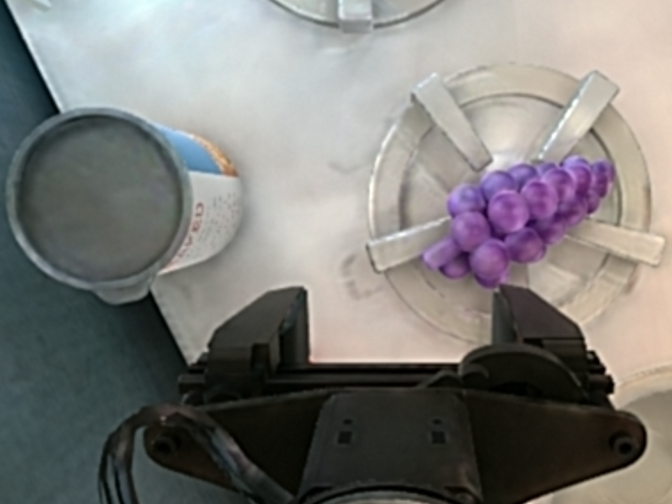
Quick one: depth of pixel (124,186)?
(A) 23.0 cm (B) 122.9 cm (C) 40.3 cm (D) 70.3 cm
(A)
Quick one: depth of the purple grapes seen at (513,232)?
(A) 52.5 cm (B) 25.4 cm
(B)
Quick one: depth of the tin can seen at (163,198)?
(A) 22.9 cm (B) 14.3 cm
(A)
